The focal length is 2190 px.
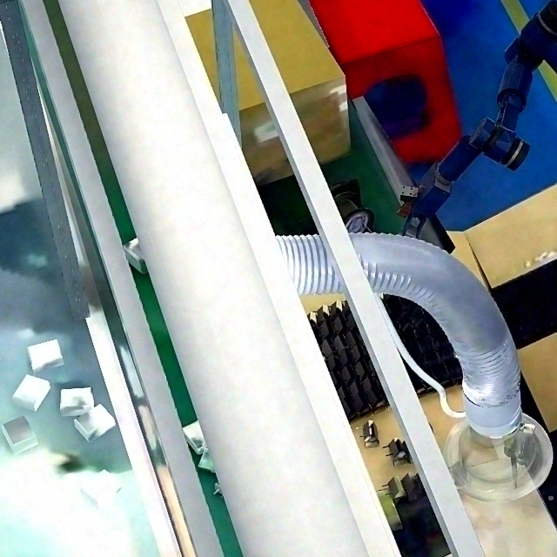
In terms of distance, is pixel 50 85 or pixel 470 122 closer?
pixel 50 85

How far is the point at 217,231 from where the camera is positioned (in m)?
3.44

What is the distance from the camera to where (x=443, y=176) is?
170.43 inches

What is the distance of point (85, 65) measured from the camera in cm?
378.9

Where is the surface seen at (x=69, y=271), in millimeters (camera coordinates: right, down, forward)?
(-459, -16, 4797)

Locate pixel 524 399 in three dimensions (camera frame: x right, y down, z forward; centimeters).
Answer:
(63.0, 31.1, 560.6)

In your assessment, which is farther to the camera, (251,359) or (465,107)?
(465,107)

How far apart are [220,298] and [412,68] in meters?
2.67

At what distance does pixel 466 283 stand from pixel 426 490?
0.62 m

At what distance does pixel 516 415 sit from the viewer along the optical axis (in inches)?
163.13

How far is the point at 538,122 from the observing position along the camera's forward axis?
6.27 metres

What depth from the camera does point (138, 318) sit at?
359.9 cm

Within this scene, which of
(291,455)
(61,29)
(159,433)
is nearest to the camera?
(291,455)

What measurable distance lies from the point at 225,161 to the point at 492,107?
8.633ft

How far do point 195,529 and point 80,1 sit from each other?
3.442 ft

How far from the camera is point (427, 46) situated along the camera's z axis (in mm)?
5865

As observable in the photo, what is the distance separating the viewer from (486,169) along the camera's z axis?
6.16 meters
